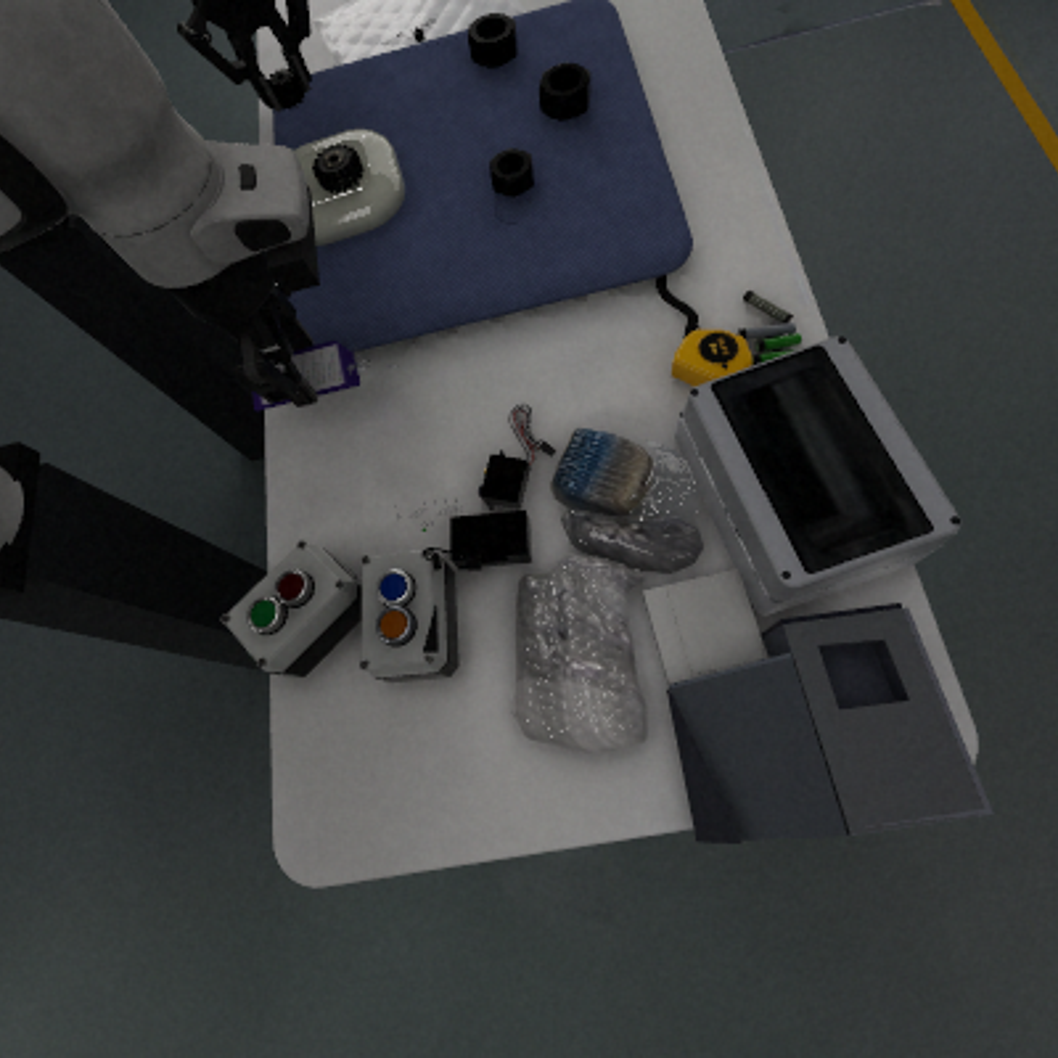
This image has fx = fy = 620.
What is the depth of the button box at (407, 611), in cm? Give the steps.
Actual size ~ 10.6 cm
Opposite edges: (405, 553), (410, 681)
Size in the image = sqrt((410 - 405)**2 + (681 - 553)**2) = 128 px
Depth = focal length * actual size / size in the image = 620 * 10.6 / 128 = 51.3 cm
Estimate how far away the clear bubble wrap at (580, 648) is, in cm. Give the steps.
Actual size ~ 16.1 cm
Opposite edges: (580, 555), (580, 750)
Size in the image = 750 - 555 = 195 px
Depth = focal length * actual size / size in the image = 620 * 16.1 / 195 = 51.2 cm
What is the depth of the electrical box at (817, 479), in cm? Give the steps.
Actual size ~ 19.3 cm
Opposite edges: (762, 362), (865, 581)
Size in the image = sqrt((865 - 762)**2 + (581 - 362)**2) = 242 px
Depth = focal length * actual size / size in the image = 620 * 19.3 / 242 = 49.4 cm
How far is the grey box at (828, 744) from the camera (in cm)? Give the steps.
Actual size ~ 14.6 cm
Opposite edges: (809, 616), (843, 835)
Size in the image = sqrt((843 - 809)**2 + (835 - 616)**2) = 222 px
Depth = focal length * actual size / size in the image = 620 * 14.6 / 222 = 40.8 cm
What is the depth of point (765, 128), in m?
1.603
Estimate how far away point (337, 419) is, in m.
0.647
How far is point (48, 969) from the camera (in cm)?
118.3
